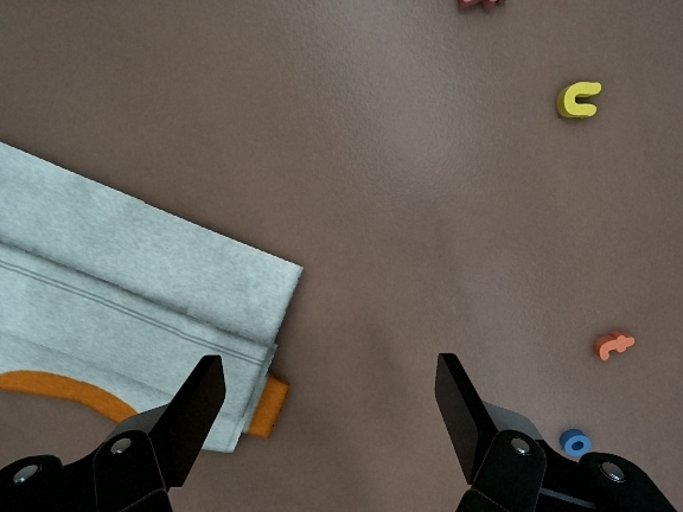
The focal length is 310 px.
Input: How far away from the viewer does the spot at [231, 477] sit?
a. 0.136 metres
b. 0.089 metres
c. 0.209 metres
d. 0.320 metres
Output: d
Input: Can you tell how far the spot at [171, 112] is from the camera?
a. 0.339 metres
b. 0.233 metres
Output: b
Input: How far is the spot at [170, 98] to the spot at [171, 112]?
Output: 0.009 metres
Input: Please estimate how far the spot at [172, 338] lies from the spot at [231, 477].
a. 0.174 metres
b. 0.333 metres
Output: a
